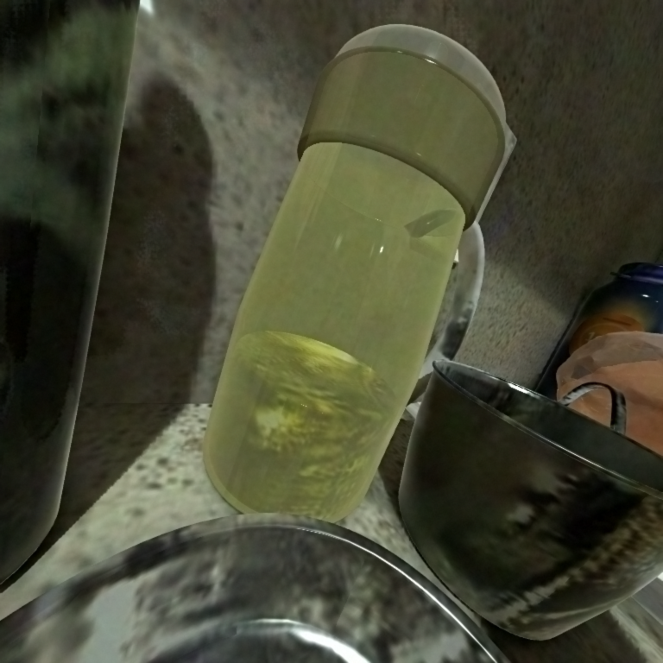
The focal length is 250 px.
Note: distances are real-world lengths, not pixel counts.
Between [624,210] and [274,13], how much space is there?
1.838 ft

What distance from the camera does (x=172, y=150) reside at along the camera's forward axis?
0.11m

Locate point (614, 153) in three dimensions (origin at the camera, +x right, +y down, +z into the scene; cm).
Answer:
(34.8, -22.0, 31.2)

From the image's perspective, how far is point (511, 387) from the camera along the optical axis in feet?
0.53

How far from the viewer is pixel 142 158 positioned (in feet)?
0.35

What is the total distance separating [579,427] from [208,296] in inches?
8.52

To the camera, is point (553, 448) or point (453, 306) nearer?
point (553, 448)

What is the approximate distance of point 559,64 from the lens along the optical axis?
0.21 metres

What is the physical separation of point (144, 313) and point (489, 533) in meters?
0.17

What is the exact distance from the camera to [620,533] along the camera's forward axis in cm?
7.3

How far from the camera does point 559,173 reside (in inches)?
10.54

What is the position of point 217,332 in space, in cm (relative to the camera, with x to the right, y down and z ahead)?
(-6.7, 0.1, 14.8)

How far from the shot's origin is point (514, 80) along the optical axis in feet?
0.63

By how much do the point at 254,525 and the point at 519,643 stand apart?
0.11m

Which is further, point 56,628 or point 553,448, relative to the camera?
point 553,448

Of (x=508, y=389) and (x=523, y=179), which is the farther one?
(x=523, y=179)

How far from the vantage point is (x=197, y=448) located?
12.6 cm

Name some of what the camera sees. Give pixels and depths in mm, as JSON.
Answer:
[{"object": "translucent yellow-green container", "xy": [362, 202], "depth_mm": 78}, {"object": "steel container", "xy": [558, 524], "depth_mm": 77}]
